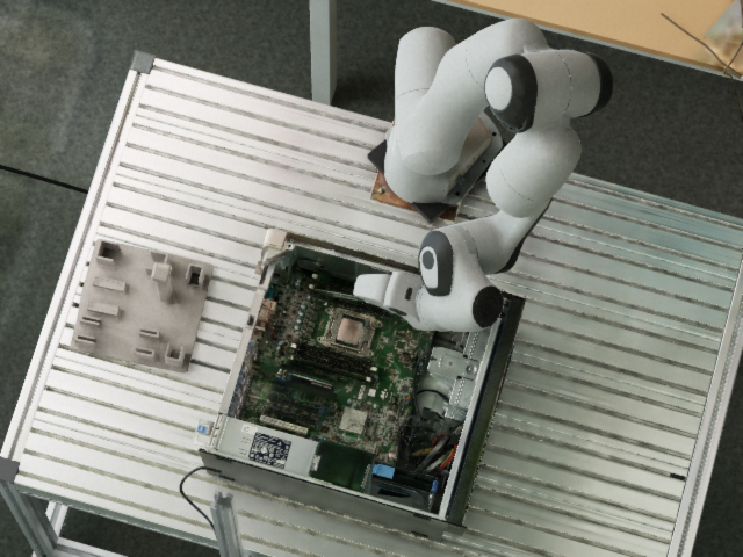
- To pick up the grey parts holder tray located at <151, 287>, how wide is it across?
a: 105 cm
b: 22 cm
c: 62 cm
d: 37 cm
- b
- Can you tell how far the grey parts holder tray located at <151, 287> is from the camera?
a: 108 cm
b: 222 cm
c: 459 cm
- c
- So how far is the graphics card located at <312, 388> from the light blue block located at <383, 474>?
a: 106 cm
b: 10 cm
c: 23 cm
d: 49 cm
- c
